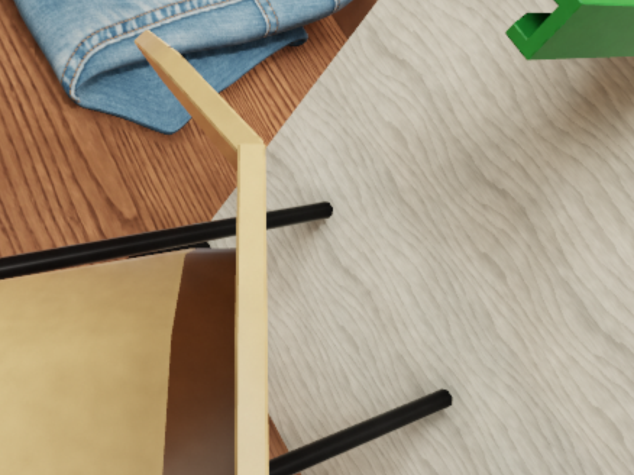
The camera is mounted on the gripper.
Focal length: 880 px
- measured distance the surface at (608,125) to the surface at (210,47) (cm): 30.8
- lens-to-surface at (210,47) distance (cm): 54.2
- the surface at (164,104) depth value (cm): 51.1
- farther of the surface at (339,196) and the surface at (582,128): surface at (339,196)
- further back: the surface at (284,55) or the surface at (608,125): surface at (284,55)
